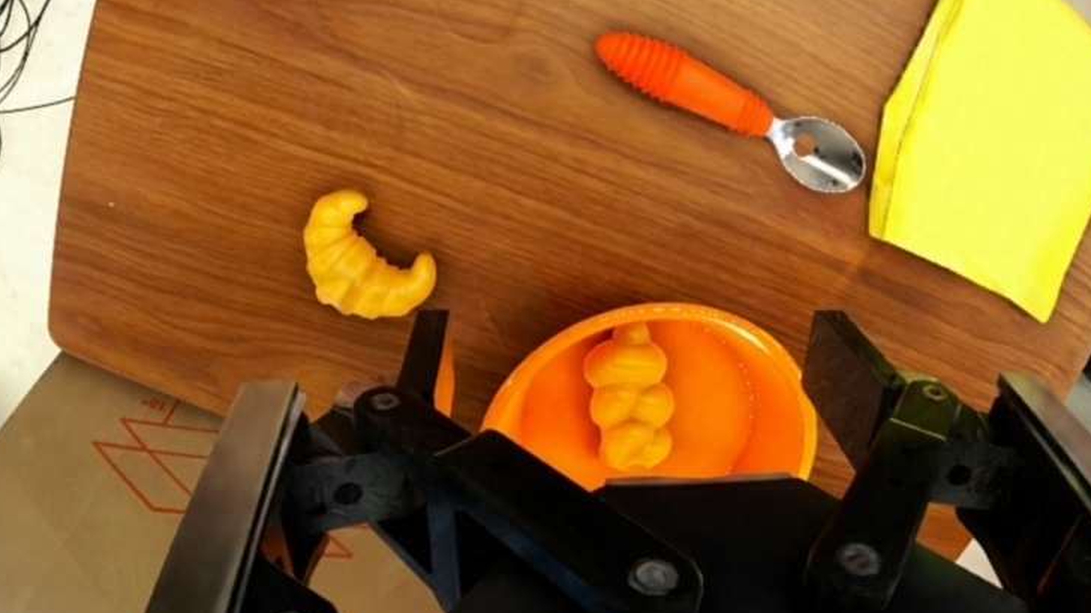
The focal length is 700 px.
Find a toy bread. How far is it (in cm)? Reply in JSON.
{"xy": [624, 420], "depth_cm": 32.1}
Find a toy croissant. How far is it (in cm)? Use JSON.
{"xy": [355, 288], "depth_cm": 30.4}
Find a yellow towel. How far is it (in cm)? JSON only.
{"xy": [1027, 143], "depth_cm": 27.1}
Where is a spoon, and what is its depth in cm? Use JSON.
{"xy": [839, 165], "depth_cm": 28.9}
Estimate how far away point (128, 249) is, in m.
0.32
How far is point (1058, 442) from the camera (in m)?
0.09
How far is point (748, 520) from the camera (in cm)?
9.0
